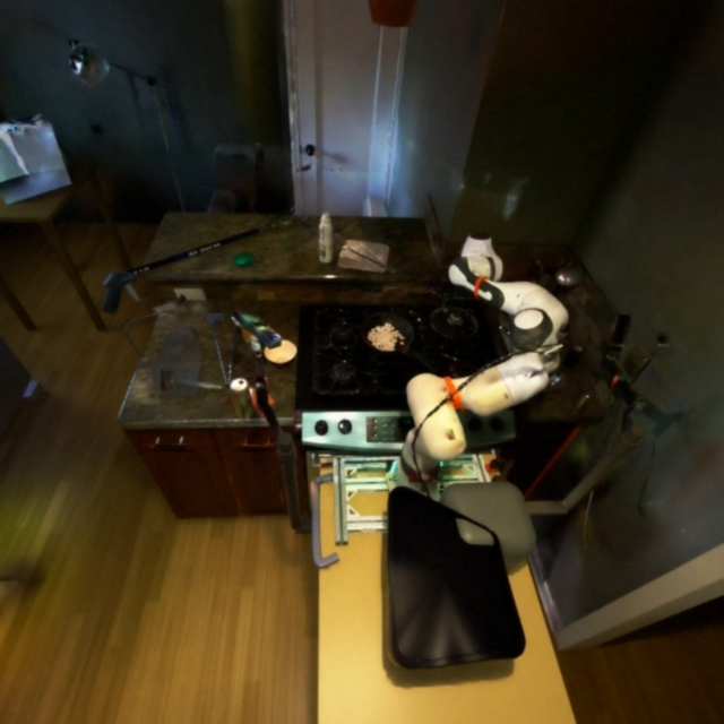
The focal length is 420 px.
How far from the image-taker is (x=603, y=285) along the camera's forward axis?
153.1 cm

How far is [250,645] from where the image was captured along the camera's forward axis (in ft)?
5.73

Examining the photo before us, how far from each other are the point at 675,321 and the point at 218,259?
62.58 inches

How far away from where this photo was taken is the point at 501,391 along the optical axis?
103.4 cm

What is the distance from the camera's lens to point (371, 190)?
314.7 cm

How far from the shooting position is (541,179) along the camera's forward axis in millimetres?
1528

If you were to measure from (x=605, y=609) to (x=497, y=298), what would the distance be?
1193 millimetres

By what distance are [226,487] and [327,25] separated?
8.389 feet

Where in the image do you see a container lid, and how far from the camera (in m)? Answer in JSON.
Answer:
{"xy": [428, 552], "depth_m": 1.022}

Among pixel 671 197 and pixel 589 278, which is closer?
pixel 671 197

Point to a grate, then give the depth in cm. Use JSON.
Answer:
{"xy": [378, 355], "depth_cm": 157.5}

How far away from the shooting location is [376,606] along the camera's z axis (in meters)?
1.14

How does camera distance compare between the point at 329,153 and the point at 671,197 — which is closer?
the point at 671,197

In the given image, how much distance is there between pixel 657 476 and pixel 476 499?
2.034 feet

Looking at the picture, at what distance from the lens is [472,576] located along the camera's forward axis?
99.3 centimetres

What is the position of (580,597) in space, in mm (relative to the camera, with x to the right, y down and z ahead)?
(865, 932, 1676)

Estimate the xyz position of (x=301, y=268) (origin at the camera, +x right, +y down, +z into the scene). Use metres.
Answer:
(-0.244, -0.376, 1.709)

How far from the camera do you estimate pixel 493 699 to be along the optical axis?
102.3cm
